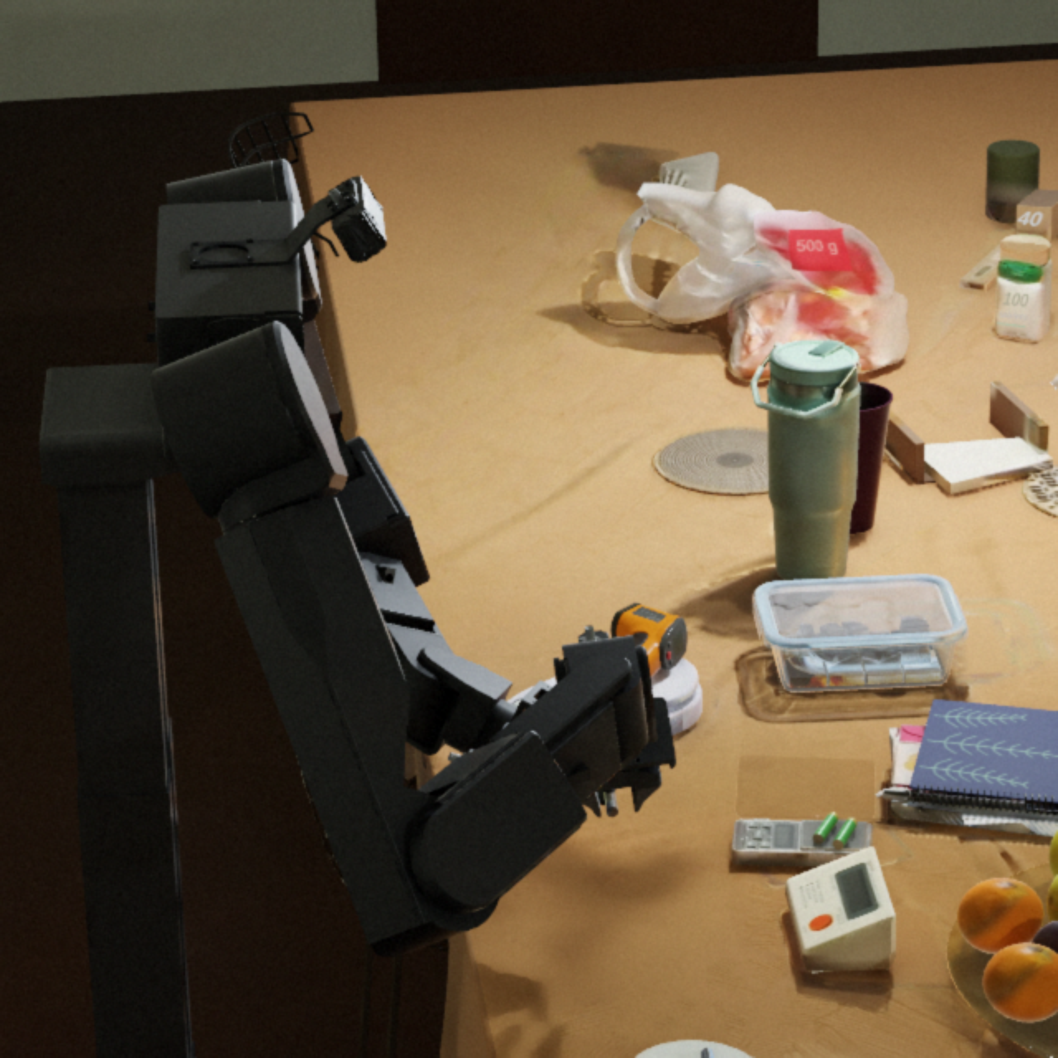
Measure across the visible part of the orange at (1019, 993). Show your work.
True span ≈ 6.2 cm
Opposite edges: (1019, 944), (1019, 1021)
Span in pixels = 1021 − 944 = 77 px
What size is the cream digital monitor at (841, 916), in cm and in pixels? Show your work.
True span ≈ 8.8 cm
Opposite edges: (793, 929), (892, 904)
Span in pixels = √((892 − 793)² + (929 − 904)²) = 102 px
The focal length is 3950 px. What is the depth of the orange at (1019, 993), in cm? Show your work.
Depth = focal length × true span ÷ span in pixels = 3950 × 6.2 ÷ 77 = 318.1 cm
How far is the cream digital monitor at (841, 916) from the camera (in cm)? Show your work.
Depth = focal length × true span ÷ span in pixels = 3950 × 8.8 ÷ 102 = 340.8 cm
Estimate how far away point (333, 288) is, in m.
4.791
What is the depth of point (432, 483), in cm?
424.0
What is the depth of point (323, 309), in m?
4.904
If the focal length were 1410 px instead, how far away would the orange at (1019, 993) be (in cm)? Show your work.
Depth = focal length × true span ÷ span in pixels = 1410 × 6.2 ÷ 77 = 113.5 cm
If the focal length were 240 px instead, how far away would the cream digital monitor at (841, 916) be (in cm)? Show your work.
Depth = focal length × true span ÷ span in pixels = 240 × 8.8 ÷ 102 = 20.7 cm
